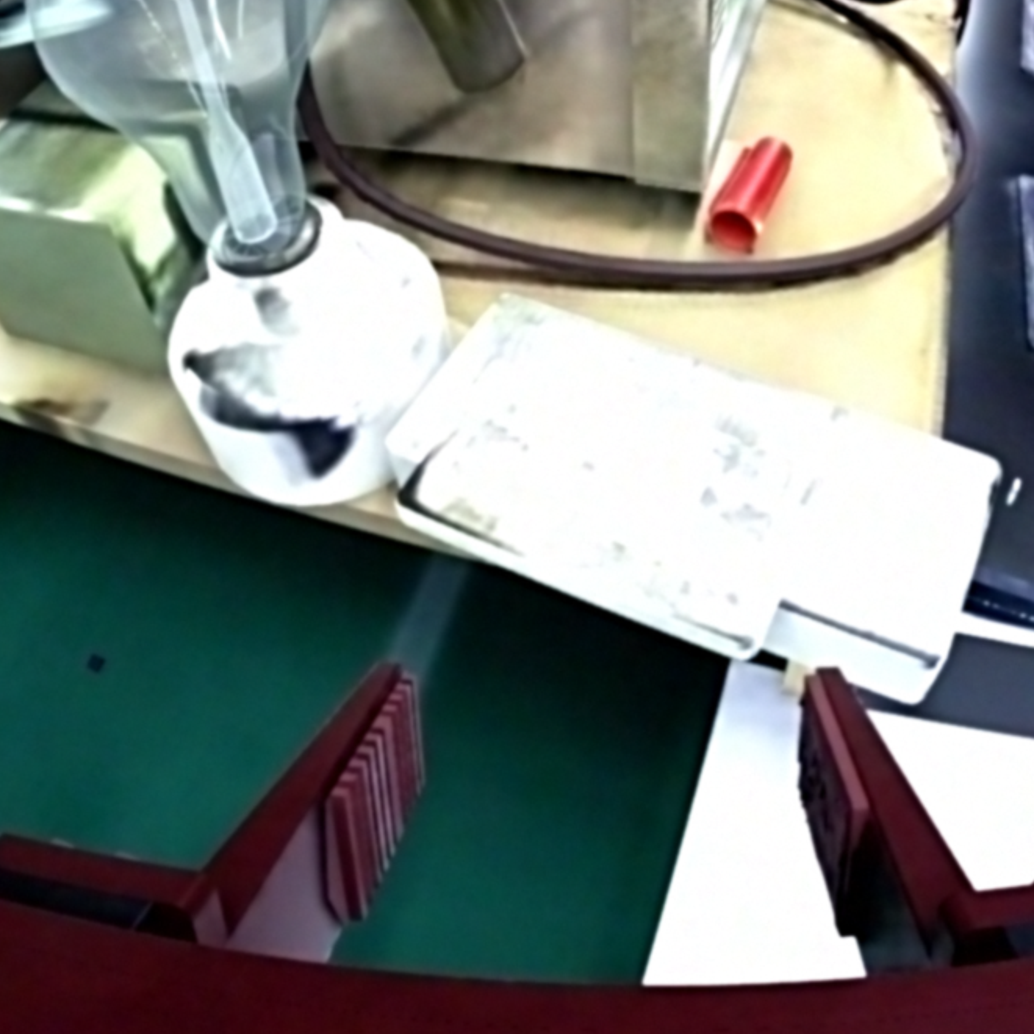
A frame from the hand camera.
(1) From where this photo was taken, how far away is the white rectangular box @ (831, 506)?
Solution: 24.1 cm
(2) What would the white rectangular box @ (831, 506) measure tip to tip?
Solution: 15.1 cm
